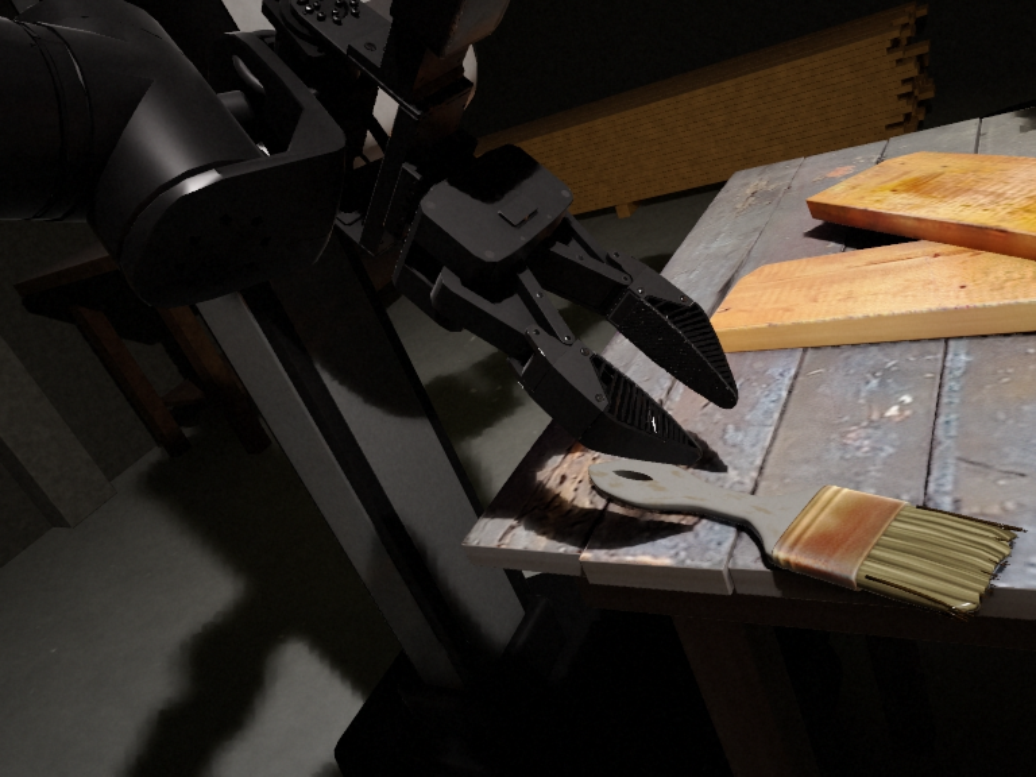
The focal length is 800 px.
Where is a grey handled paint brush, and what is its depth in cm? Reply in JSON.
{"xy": [951, 565], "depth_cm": 31.3}
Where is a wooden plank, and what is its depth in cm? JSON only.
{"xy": [997, 207], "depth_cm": 50.1}
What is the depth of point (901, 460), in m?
0.392
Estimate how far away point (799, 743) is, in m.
0.595
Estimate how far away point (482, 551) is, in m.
0.469
